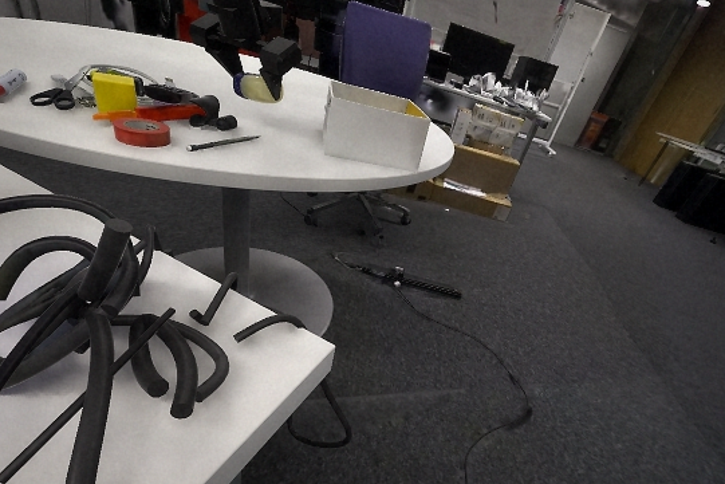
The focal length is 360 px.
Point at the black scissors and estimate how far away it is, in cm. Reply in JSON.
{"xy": [58, 93], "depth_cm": 53.8}
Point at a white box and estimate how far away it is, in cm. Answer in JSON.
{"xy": [359, 130], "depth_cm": 62.9}
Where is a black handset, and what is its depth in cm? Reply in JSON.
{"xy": [153, 93], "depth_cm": 53.8}
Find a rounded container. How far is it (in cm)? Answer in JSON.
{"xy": [243, 83], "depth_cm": 62.8}
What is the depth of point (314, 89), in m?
1.151
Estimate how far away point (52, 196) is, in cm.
17.1
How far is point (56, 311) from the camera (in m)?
0.149
